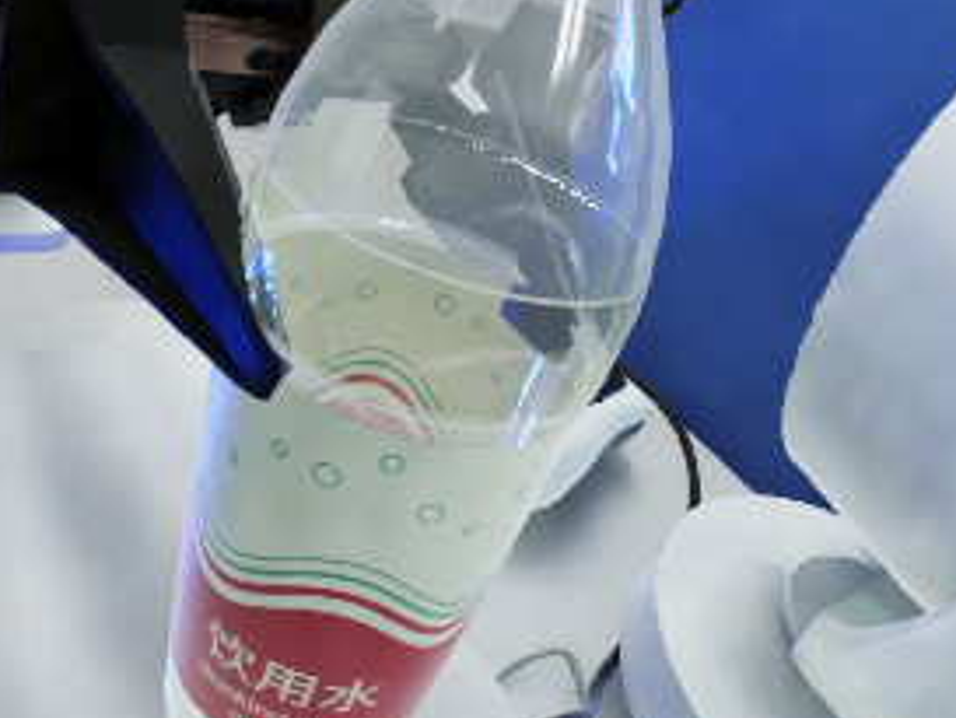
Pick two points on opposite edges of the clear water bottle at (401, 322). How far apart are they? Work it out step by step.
Actual size ≈ 5.3 cm
Edges: (245, 271), (598, 388)
Apparent size = √((598 - 245)² + (388 - 271)²) = 372 px
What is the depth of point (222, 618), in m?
0.143
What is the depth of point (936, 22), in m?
0.347
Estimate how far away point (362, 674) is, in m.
0.143
